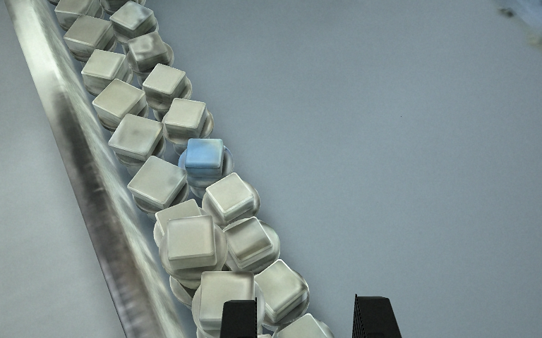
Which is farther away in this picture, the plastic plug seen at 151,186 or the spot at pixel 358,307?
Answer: The plastic plug seen at 151,186 is further away.
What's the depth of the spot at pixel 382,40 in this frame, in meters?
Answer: Estimated at 0.372 m.
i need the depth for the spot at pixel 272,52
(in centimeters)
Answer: Around 37.1 cm.
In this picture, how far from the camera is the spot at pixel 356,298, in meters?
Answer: I'd estimate 0.164 m.
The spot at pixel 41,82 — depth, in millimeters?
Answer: It's roughly 304 mm from the lens.
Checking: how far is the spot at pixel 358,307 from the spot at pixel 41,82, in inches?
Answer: The distance is about 8.2 in.
